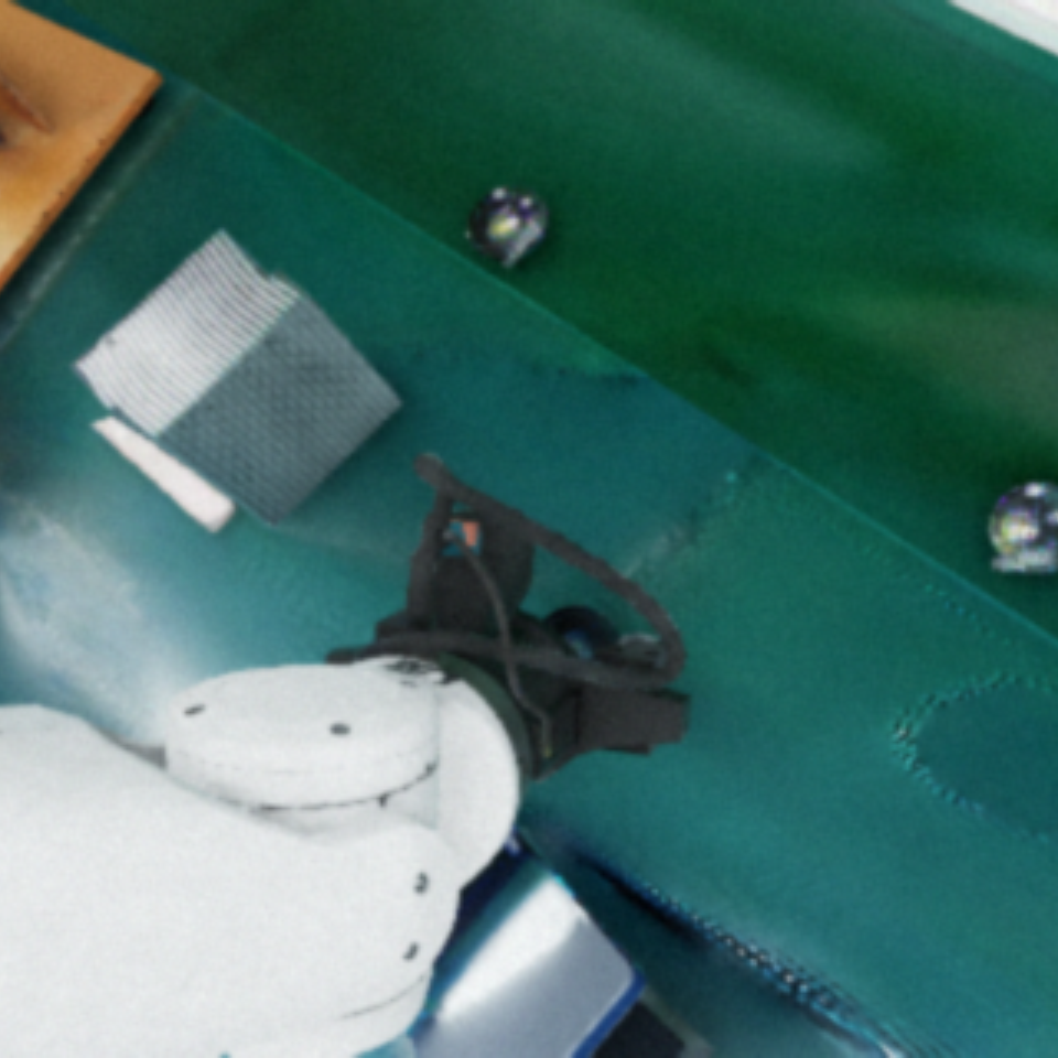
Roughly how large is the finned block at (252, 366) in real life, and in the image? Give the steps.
Real size ≈ 9.3 cm
Edges: (167, 452), (317, 302)
Size in the image = √((317 − 167)² + (452 − 302)²) = 212 px
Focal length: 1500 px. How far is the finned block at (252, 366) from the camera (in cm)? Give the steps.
Distance = focal length × real size ÷ size in the image = 1500 × 9.3 ÷ 212 = 65.8 cm
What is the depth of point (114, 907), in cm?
34.2
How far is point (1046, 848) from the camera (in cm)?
63.0
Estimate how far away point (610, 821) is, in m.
0.67
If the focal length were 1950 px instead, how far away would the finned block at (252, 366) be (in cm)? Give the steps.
Distance = focal length × real size ÷ size in the image = 1950 × 9.3 ÷ 212 = 85.5 cm
